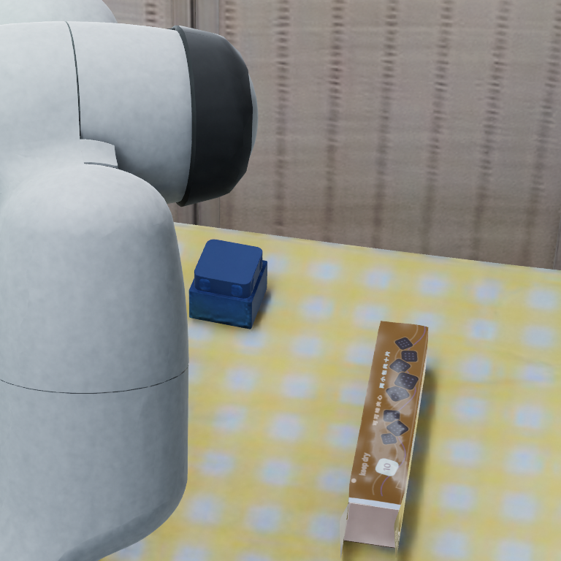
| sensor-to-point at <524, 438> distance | 1.6 metres |
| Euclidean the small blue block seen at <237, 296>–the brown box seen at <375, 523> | 0.3 metres |
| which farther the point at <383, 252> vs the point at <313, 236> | the point at <313, 236> |
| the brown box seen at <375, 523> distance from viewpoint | 1.5 metres |
